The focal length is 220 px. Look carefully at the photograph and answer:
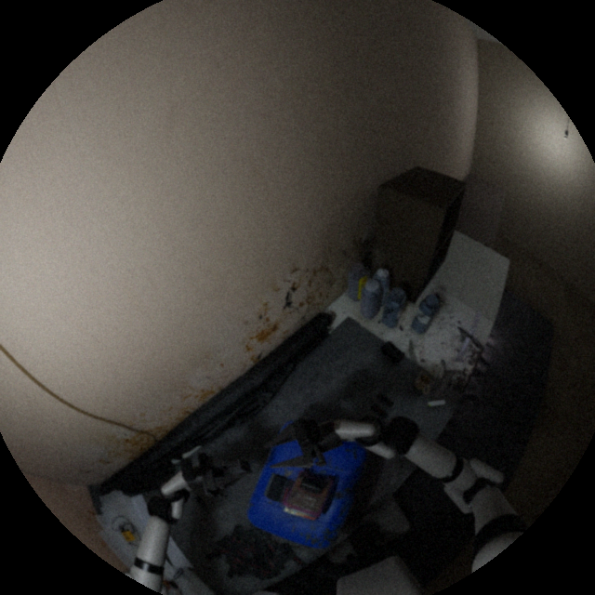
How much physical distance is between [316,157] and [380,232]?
1.515 ft

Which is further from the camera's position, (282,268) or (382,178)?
(382,178)

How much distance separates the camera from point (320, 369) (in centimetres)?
85.3

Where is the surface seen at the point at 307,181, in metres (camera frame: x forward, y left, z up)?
(0.579, -0.028, 0.327)

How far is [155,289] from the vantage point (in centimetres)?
43.8

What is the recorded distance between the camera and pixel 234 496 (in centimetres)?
55.5

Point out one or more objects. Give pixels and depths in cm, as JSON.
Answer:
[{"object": "bottle", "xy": [366, 308], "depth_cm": 90.4}]

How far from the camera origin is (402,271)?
0.914 metres

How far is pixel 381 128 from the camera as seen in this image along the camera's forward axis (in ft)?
2.131

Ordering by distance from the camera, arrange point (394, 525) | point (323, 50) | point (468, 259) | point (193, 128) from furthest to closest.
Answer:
point (468, 259), point (394, 525), point (323, 50), point (193, 128)

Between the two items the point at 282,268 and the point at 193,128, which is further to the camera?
the point at 282,268

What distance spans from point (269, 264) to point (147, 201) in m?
0.386

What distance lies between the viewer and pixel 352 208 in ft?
2.587

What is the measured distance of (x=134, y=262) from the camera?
0.373 meters

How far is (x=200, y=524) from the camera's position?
0.468 meters

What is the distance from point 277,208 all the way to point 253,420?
2.407 ft

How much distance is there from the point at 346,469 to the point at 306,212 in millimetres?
710

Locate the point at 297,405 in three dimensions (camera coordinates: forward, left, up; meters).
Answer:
(0.770, 0.002, -0.402)
